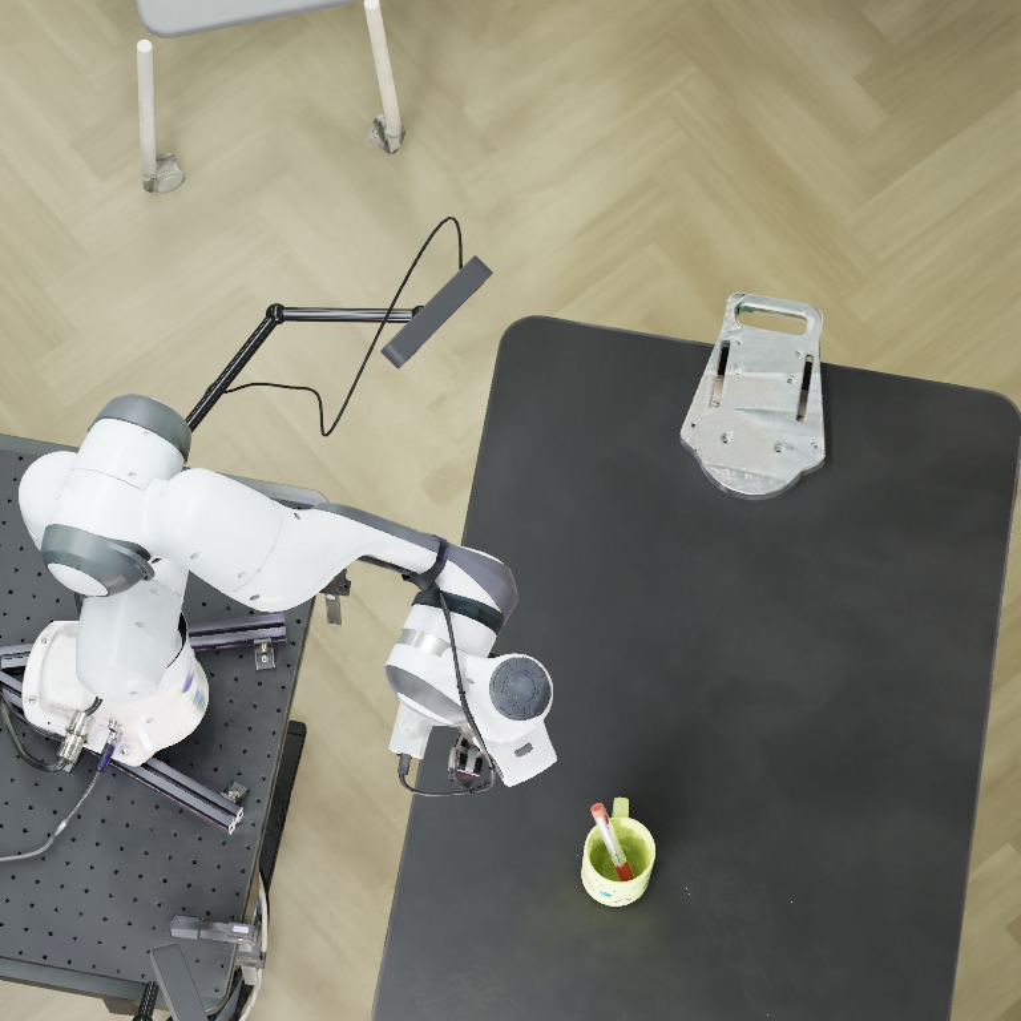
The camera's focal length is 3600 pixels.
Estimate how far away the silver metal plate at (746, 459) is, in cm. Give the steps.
True span: about 16.3 cm
Edge pixels: (698, 388), (822, 409)
Span in pixels = sqrt((822 - 698)^2 + (409 - 388)^2) = 126 px
Depth = focal length * true span / span in pixels = 3600 * 16.3 / 126 = 465.7 cm
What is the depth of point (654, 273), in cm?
557.3
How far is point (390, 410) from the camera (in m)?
5.47
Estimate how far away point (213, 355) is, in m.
5.50
